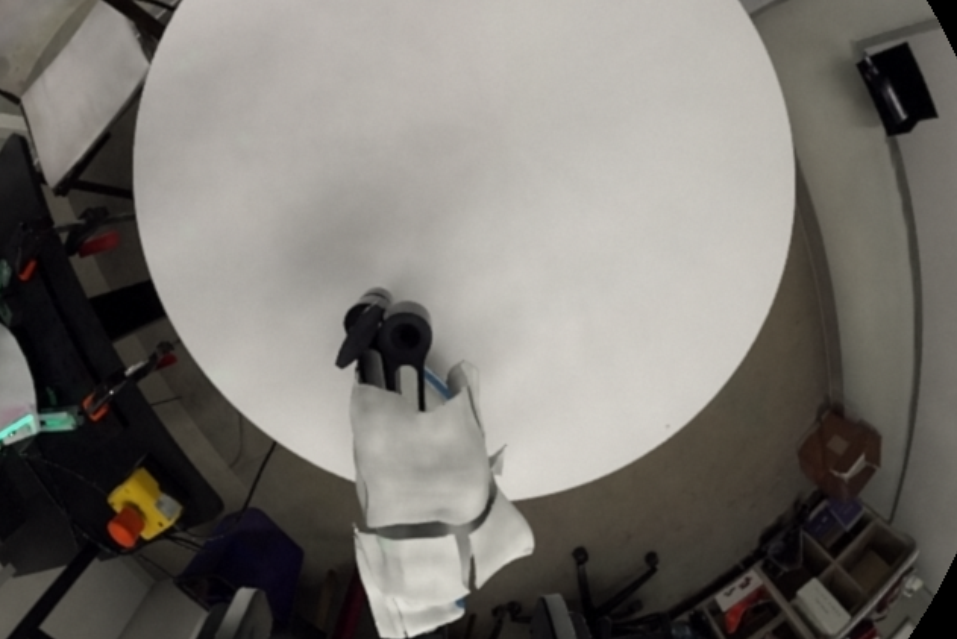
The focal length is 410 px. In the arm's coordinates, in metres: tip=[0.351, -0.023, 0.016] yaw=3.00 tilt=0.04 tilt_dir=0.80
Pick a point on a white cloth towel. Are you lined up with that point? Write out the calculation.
White cloth towel: pixel (407, 547)
Spot straight below the gripper: (410, 466)
Gap right in the image ≈ -0.003 m
Gap up in the image ≈ -0.052 m
Image right, in the arm's axes = (cos(yaw), sin(yaw)) = (cos(3.00), sin(3.00)) = (-0.990, 0.141)
Image up, in the arm's axes = (-sin(yaw), cos(yaw)) = (-0.141, -0.990)
Move = gap right × image right + gap up × image up = -0.003 × (-0.990, 0.141) + (-0.052) × (-0.141, -0.990) = (0.010, 0.051) m
Target = tip + move = (0.351, -0.023) + (0.010, 0.051) = (0.361, 0.028) m
Distance to move = √(0.010² + 0.051²) = 0.052 m
Lined up (within 0.02 m)? 0.052 ≥ 0.02, so no
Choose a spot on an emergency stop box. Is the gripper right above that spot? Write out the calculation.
Emergency stop box: pixel (144, 498)
Spot straight below the gripper: (410, 466)
Gap right in the image ≈ -0.316 m
Gap up in the image ≈ -0.182 m
Image right, in the arm's axes = (cos(yaw), sin(yaw)) = (cos(3.00), sin(3.00)) = (-0.990, 0.141)
Image up, in the arm's axes = (-sin(yaw), cos(yaw)) = (-0.141, -0.990)
Move = gap right × image right + gap up × image up = -0.316 × (-0.990, 0.141) + (-0.182) × (-0.141, -0.990) = (0.339, 0.136) m
Target = tip + move = (0.351, -0.023) + (0.339, 0.136) = (0.690, 0.113) m
Distance to move = √(0.339² + 0.136²) = 0.365 m
Lined up (within 0.02 m)? 0.365 ≥ 0.02, so no
